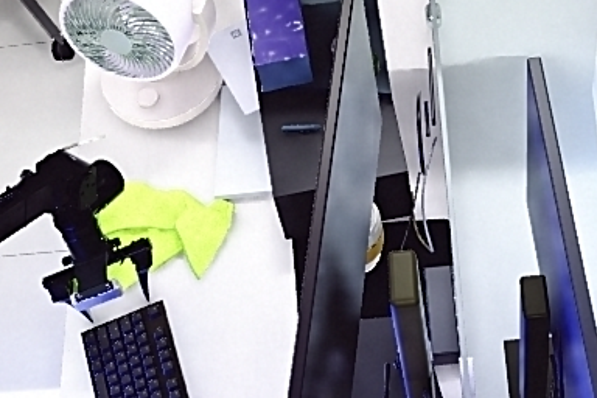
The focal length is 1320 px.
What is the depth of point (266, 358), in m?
1.898
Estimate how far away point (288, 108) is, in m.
1.967
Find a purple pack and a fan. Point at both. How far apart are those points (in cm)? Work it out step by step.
Purple pack: pixel (268, 34), depth ~ 193.9 cm
Fan: pixel (162, 55), depth ~ 197.9 cm
Offset in the image plane ~ 16.1 cm
Depth offset = 197.9 - 193.9 = 4.0 cm
Straight-line distance = sqrt(offset in the image plane**2 + depth offset**2) = sqrt(16.1**2 + 4.0**2) = 16.6 cm
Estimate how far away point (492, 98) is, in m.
2.062
